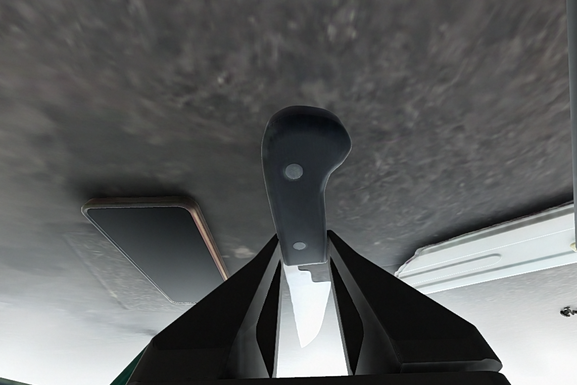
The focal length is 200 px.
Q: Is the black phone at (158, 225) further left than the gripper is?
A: Yes
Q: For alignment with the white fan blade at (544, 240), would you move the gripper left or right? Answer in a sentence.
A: Horizontally, the white fan blade at (544, 240) is offset from the gripper to the right.
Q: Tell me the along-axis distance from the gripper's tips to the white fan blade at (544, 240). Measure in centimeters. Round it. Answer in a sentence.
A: The fingertips would draw even with the white fan blade at (544, 240) after a forward move of 5 centimeters.
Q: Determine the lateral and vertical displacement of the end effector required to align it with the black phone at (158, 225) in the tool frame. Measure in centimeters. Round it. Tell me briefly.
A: Go 12 centimeters to the left and 2 centimeters down.
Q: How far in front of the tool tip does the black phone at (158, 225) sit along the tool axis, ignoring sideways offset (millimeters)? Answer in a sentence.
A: The remaining forward travel before the fingers are even with the black phone at (158, 225) is 43 millimeters.
